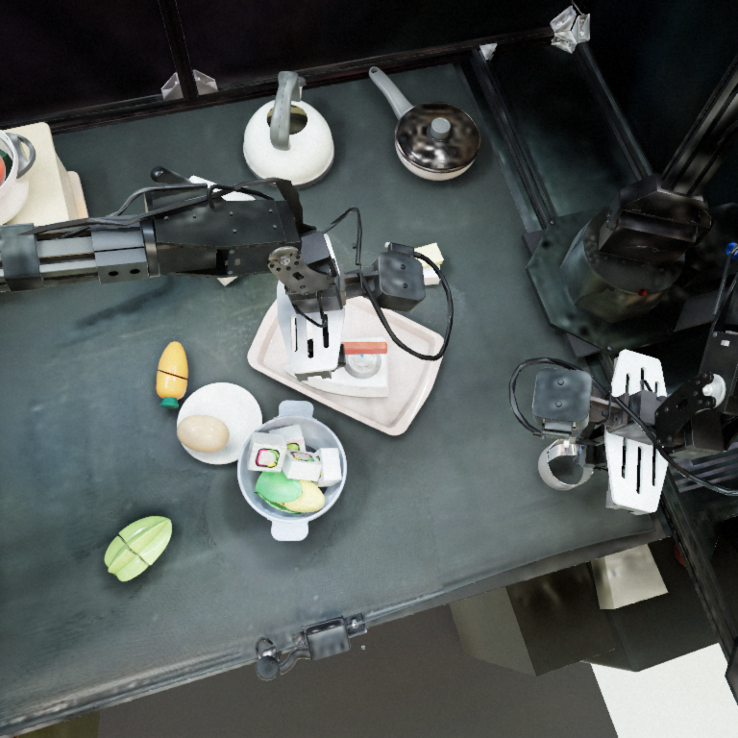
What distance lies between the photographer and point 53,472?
74.5 centimetres

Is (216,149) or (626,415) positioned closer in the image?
(626,415)

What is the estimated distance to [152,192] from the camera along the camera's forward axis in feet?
1.631

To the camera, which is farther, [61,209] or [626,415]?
[61,209]

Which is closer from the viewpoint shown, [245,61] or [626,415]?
[626,415]

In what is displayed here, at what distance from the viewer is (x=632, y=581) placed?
0.944 metres

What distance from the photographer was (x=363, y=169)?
0.921m

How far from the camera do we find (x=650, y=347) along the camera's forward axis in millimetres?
856

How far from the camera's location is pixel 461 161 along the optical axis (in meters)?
0.887

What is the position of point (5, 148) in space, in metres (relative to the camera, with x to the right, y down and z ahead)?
(-0.410, -0.248, 0.731)

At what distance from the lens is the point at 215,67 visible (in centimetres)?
91.0

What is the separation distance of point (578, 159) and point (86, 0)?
26.78 inches

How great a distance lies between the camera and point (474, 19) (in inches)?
38.05

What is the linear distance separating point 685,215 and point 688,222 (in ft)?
0.036

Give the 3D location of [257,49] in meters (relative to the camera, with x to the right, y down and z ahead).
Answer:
(-0.156, -0.444, 0.902)

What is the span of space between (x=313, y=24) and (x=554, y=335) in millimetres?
537

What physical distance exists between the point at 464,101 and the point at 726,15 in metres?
0.352
